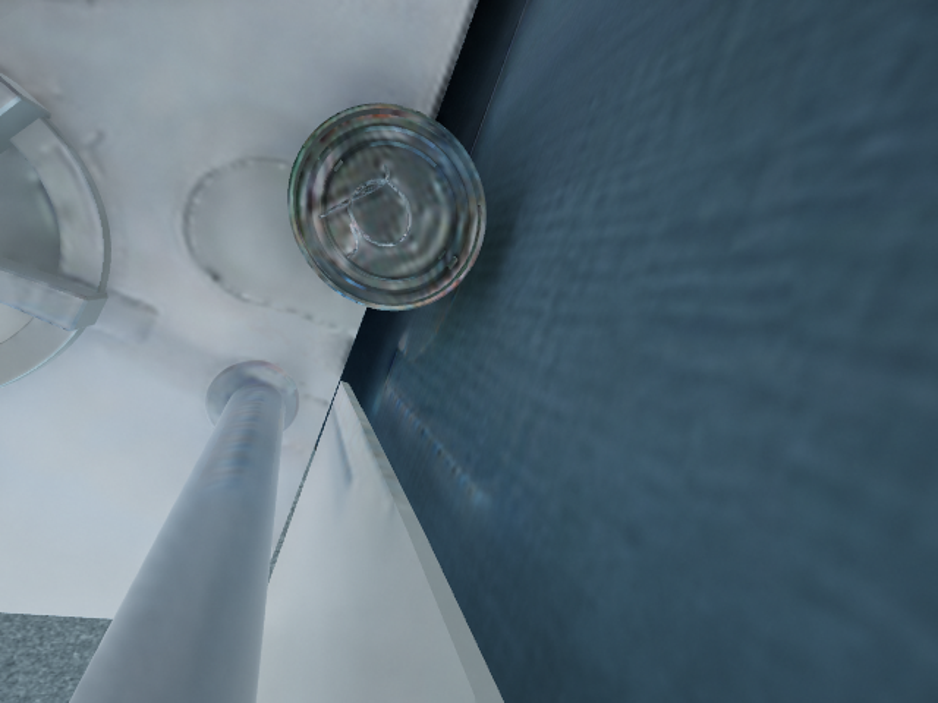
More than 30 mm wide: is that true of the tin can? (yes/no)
yes
